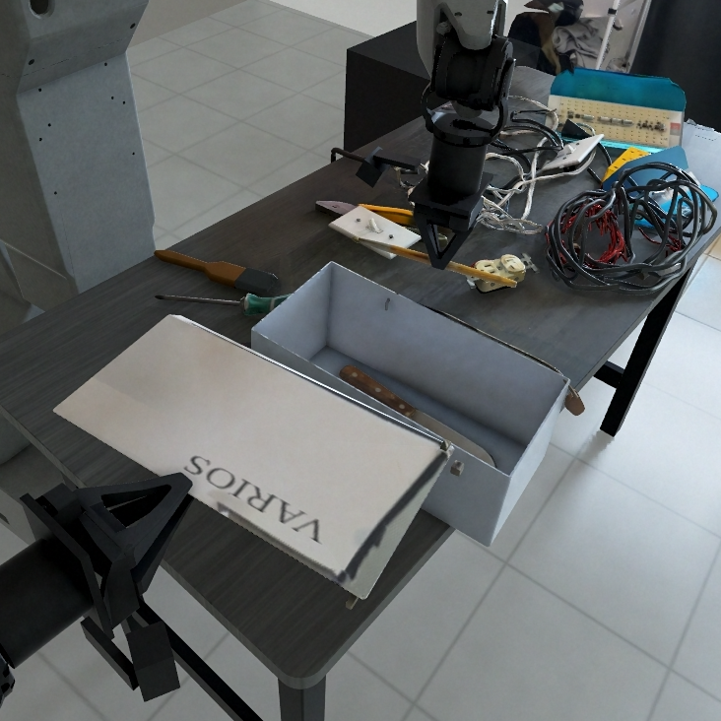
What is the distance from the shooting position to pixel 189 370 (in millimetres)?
611

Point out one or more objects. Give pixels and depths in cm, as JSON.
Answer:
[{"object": "wooden stick", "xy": [389, 247], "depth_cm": 84.2}, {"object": "wide brush", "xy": [231, 280], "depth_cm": 94.4}, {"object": "green screwdriver", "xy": [246, 306], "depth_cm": 89.5}, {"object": "black cable coil", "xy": [619, 190], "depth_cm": 106.1}]

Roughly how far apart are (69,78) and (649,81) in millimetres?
991

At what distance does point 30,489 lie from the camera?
1283 millimetres

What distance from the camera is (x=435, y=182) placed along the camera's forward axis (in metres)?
0.749

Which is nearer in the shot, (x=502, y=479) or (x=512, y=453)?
(x=502, y=479)

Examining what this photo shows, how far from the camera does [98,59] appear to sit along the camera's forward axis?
0.916 metres

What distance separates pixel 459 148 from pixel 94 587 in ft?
1.686

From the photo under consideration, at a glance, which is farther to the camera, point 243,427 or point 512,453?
point 512,453

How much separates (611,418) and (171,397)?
4.541ft

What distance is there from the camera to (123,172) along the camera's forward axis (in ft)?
3.404

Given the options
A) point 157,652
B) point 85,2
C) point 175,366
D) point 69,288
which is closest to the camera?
point 157,652

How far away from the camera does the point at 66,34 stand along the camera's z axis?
2.656 ft

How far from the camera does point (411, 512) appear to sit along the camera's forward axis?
0.516 m

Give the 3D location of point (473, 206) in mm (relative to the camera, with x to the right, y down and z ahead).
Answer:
(116, -158, 739)

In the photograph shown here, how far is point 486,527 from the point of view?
2.208 feet

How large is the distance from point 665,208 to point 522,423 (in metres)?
0.579

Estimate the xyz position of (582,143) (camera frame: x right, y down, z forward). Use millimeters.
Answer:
(380, -372, 1231)
